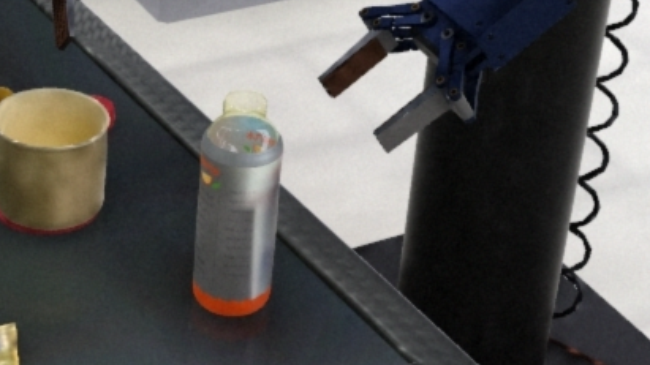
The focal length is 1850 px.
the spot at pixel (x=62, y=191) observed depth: 1.4 metres
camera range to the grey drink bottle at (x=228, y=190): 1.3 metres
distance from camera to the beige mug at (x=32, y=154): 1.4 metres
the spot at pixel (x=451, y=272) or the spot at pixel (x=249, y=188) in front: the spot at pixel (x=249, y=188)
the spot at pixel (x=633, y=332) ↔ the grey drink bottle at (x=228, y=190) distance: 0.8 metres
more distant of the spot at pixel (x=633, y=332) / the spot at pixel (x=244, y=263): the spot at pixel (x=633, y=332)
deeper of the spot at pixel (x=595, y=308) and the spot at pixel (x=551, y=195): the spot at pixel (x=595, y=308)
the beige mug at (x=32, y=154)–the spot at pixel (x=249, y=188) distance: 0.2 metres
